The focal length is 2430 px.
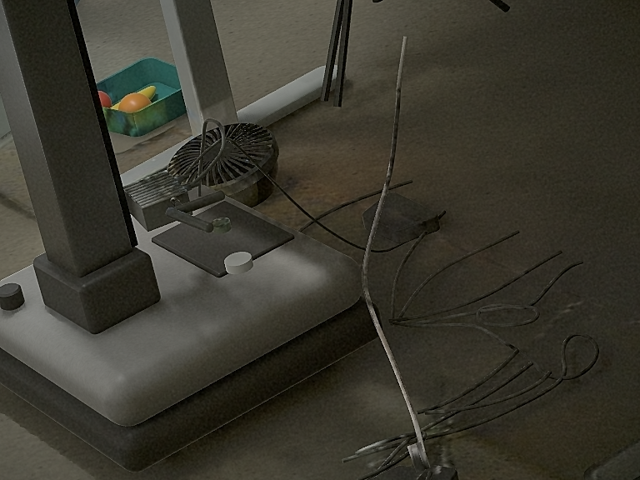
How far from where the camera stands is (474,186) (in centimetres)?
425.5

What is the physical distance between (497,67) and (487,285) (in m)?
0.821

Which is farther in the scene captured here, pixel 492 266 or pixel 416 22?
pixel 416 22

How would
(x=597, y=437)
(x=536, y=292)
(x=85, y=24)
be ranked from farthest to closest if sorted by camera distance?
(x=85, y=24) → (x=536, y=292) → (x=597, y=437)

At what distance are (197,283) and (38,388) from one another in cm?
29.5

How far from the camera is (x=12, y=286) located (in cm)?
379.6

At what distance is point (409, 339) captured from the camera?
3849 mm

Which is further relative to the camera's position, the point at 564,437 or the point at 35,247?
the point at 35,247

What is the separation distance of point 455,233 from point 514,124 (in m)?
0.392

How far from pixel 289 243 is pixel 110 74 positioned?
4.222 feet

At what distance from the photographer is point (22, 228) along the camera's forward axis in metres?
4.451

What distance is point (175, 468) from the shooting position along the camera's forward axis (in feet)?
11.990

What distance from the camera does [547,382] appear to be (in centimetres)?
366.2

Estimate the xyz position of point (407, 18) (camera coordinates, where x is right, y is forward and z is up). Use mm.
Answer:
(179, 4939, 450)

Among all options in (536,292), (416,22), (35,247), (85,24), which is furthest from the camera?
(85,24)

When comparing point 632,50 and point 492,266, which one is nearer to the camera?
point 492,266

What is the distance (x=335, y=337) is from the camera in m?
3.734

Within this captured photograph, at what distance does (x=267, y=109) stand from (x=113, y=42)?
63.9 cm

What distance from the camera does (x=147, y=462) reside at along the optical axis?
358.7cm

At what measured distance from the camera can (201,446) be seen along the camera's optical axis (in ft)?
12.123

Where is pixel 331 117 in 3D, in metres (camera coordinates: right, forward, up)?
(0.021, 4.609, 0.233)

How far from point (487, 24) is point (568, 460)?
155.4 centimetres

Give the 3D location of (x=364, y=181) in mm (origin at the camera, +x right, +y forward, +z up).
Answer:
(80, 4352, 105)
